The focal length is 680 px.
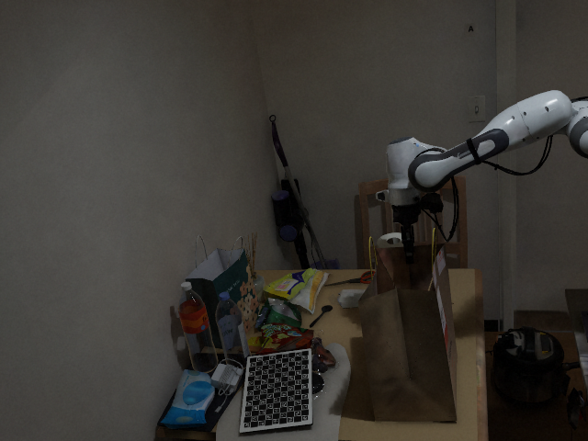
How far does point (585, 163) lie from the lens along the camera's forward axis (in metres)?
2.886

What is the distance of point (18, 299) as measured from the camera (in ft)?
4.604

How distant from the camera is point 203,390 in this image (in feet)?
6.582

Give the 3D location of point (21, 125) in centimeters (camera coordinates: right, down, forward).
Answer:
(-57.4, -20.0, 142.6)

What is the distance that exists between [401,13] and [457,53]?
0.939 feet

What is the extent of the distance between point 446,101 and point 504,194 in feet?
1.645

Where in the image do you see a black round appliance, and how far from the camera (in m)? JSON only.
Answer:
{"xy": [535, 355], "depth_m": 2.788}

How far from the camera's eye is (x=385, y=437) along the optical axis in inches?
70.03

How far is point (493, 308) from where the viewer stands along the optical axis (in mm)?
3306

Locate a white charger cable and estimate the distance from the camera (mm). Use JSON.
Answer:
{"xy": [228, 375], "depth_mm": 2044}

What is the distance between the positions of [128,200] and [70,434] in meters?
0.621

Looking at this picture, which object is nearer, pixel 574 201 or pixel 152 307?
pixel 152 307

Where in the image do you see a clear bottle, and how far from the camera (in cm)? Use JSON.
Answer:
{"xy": [191, 312], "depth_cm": 201.5}

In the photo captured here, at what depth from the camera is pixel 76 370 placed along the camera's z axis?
62.84 inches

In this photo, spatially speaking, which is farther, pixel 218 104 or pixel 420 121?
pixel 420 121

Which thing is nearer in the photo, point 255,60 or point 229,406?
point 229,406

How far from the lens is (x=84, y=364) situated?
1626 millimetres

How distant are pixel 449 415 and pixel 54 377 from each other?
998mm

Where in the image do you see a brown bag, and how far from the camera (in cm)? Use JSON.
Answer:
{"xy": [394, 320], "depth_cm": 173.5}

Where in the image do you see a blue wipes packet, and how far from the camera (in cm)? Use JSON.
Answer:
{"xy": [187, 400], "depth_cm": 197.2}

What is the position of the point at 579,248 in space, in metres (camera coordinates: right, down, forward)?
(1.292, 0.127, 3.065)

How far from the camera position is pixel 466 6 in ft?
8.913
